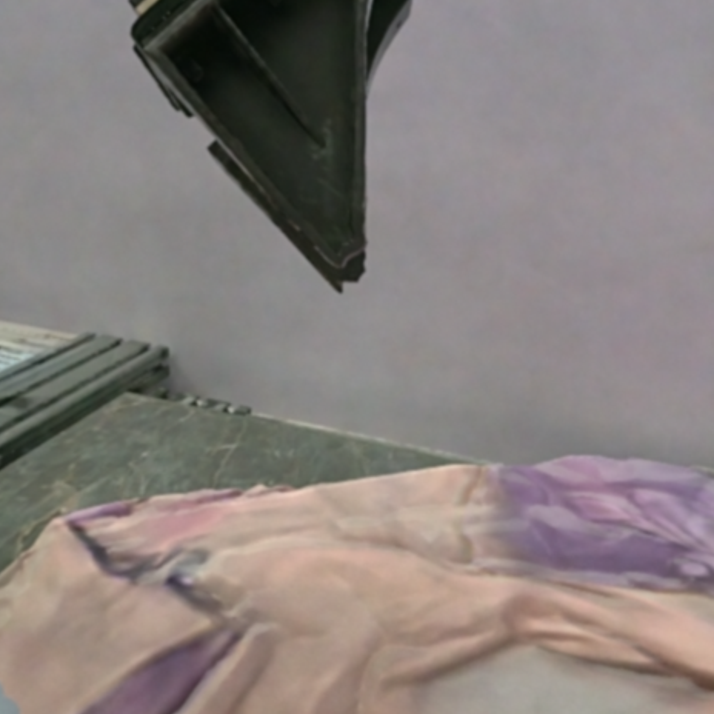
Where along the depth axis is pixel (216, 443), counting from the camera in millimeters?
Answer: Approx. 474 millimeters
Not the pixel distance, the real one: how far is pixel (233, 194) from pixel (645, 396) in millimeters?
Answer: Approx. 350 millimeters
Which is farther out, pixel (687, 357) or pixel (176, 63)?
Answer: Pixel (687, 357)
